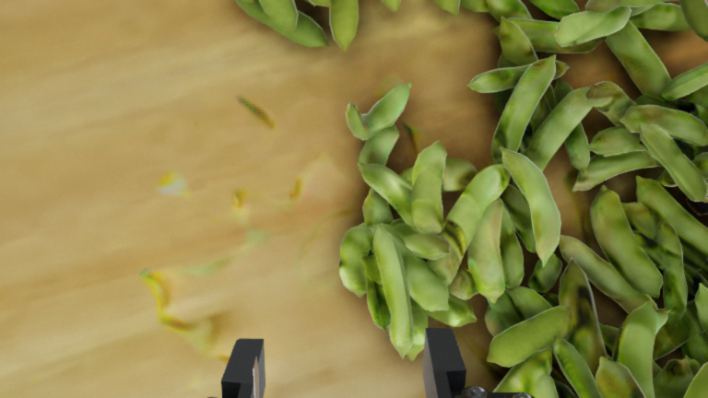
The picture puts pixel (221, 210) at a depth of 277 mm.
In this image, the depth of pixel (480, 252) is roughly 254 mm.
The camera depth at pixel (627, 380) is 221 mm.
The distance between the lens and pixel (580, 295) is 259 mm.
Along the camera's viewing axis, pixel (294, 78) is 288 mm out.
